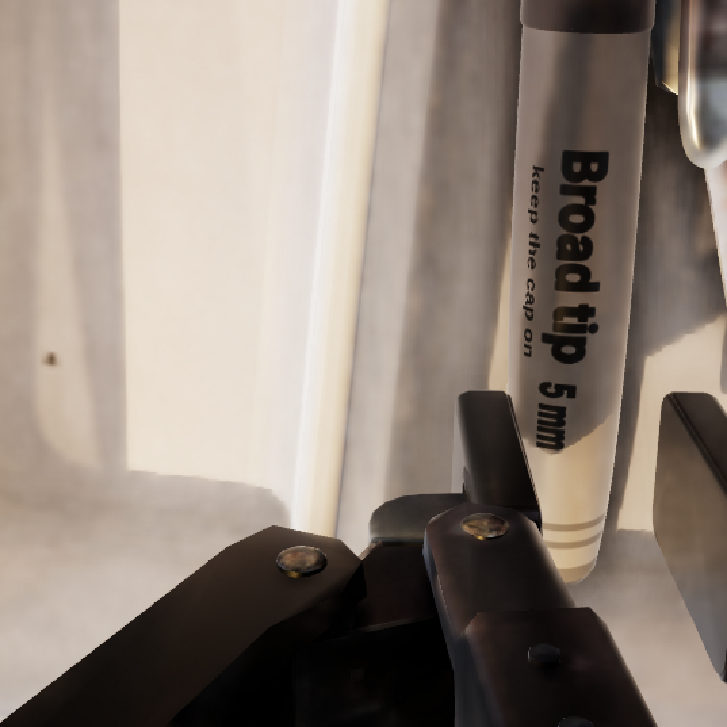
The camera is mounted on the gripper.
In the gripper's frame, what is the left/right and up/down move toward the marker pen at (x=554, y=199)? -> left by 0.3 cm and up by 3.4 cm
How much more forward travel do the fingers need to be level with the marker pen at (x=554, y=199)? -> 1.2 cm
